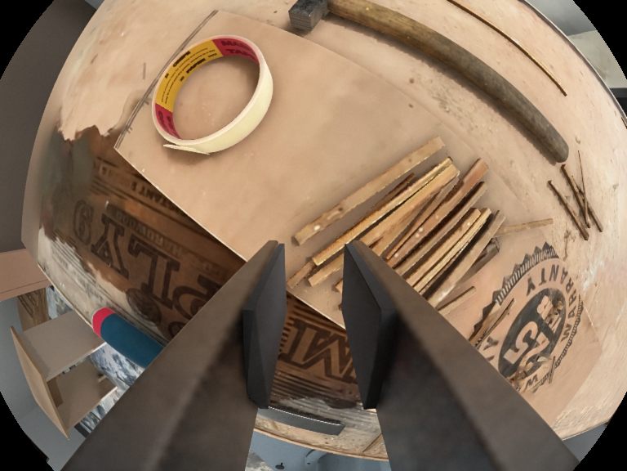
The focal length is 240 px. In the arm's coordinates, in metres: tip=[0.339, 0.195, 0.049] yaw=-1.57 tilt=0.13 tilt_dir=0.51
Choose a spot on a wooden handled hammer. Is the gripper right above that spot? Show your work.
Wooden handled hammer: at (442, 45)
Going straight down, the gripper lands at: (319, 255)
Gap right in the image ≈ 0.099 m
Gap up in the image ≈ 0.164 m
Image right, in the arm's axes = (cos(yaw), sin(yaw)) = (cos(-1.57), sin(-1.57)) = (0.001, -1.000)
Image up, in the arm's axes = (-sin(yaw), cos(yaw)) = (1.000, 0.001)
Move = gap right · image right + gap up · image up = 0.099 · (0.001, -1.000) + 0.164 · (1.000, 0.001) = (0.164, -0.099) m
Goal = tip + move = (0.339, 0.195) + (0.164, -0.099) = (0.503, 0.096) m
Length of the move = √(0.164² + (-0.099)²) = 0.192 m
Lined up (within 0.02 m)? 0.192 ≥ 0.02, so no
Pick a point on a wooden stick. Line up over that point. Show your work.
Wooden stick: at (480, 331)
Going straight down, the gripper lands at: (319, 255)
Gap right in the image ≈ 0.128 m
Gap up in the image ≈ -0.063 m
Image right, in the arm's axes = (cos(yaw), sin(yaw)) = (cos(-1.57), sin(-1.57)) = (0.001, -1.000)
Image up, in the arm's axes = (-sin(yaw), cos(yaw)) = (1.000, 0.001)
Move = gap right · image right + gap up · image up = 0.128 · (0.001, -1.000) + (-0.063) · (1.000, 0.001) = (-0.063, -0.128) m
Goal = tip + move = (0.339, 0.195) + (-0.063, -0.128) = (0.276, 0.067) m
Length of the move = √((-0.063)² + (-0.128)²) = 0.143 m
Lined up before the move (within 0.02 m)? 0.143 ≥ 0.02, so no
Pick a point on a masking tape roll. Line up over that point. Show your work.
Masking tape roll: at (162, 111)
Going straight down, the gripper lands at: (319, 255)
Gap right in the image ≈ -0.113 m
Gap up in the image ≈ 0.102 m
Image right, in the arm's axes = (cos(yaw), sin(yaw)) = (cos(-1.57), sin(-1.57)) = (0.001, -1.000)
Image up, in the arm's axes = (-sin(yaw), cos(yaw)) = (1.000, 0.001)
Move = gap right · image right + gap up · image up = -0.113 · (0.001, -1.000) + 0.102 · (1.000, 0.001) = (0.102, 0.113) m
Goal = tip + move = (0.339, 0.195) + (0.102, 0.113) = (0.441, 0.308) m
Length of the move = √(0.102² + 0.113²) = 0.152 m
Lined up before the move (within 0.02 m)? 0.152 ≥ 0.02, so no
